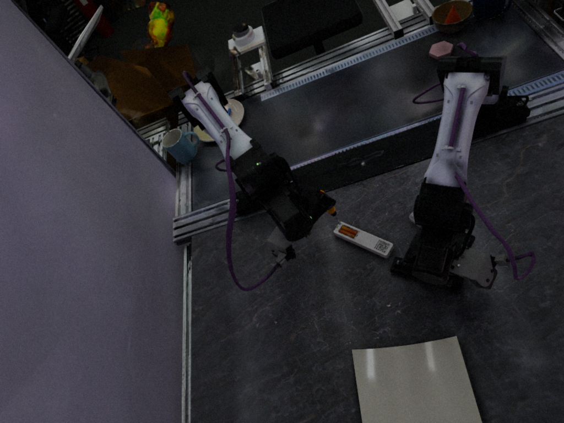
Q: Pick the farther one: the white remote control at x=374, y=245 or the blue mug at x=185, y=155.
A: the blue mug
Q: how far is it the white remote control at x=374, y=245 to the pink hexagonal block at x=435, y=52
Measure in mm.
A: 668 millimetres
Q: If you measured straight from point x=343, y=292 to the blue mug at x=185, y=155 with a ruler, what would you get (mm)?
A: 728 millimetres
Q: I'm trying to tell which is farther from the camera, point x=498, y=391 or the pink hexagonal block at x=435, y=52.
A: the pink hexagonal block at x=435, y=52
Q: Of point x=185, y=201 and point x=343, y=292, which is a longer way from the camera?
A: point x=185, y=201
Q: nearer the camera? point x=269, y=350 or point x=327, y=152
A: point x=269, y=350
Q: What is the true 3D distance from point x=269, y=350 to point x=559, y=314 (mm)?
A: 593 millimetres
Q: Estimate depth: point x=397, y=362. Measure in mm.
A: 785 millimetres
